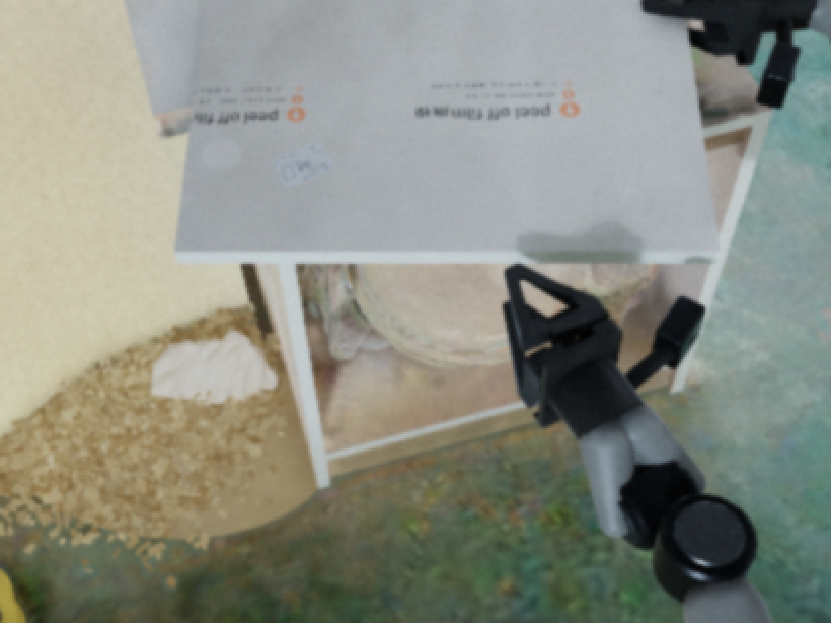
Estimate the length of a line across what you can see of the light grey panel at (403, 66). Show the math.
True span ≈ 44.2 cm
Edges: (196, 66), (693, 66)
Span in pixels = 693 - 196 = 497 px
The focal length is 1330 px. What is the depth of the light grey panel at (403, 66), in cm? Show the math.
Depth = focal length × true span / span in pixels = 1330 × 44.2 / 497 = 118.3 cm
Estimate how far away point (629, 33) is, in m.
1.195
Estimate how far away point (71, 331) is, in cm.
188.5
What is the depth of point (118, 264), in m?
1.837
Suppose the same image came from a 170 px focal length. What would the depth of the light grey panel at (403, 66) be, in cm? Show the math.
Depth = focal length × true span / span in pixels = 170 × 44.2 / 497 = 15.1 cm
